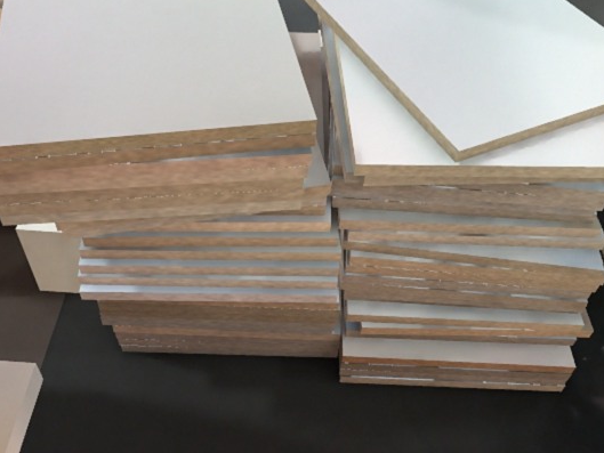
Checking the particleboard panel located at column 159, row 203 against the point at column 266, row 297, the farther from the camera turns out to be the point at column 266, row 297.
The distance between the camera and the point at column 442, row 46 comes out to 0.613 meters.
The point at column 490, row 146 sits 0.532 meters from the camera.
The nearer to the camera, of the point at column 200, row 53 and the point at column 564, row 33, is the point at column 200, row 53.
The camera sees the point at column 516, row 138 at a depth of 0.542 meters.
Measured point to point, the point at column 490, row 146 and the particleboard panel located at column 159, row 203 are 0.267 meters apart.
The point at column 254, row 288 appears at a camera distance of 0.614 meters.
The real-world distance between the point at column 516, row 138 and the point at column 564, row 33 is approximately 0.167 meters.
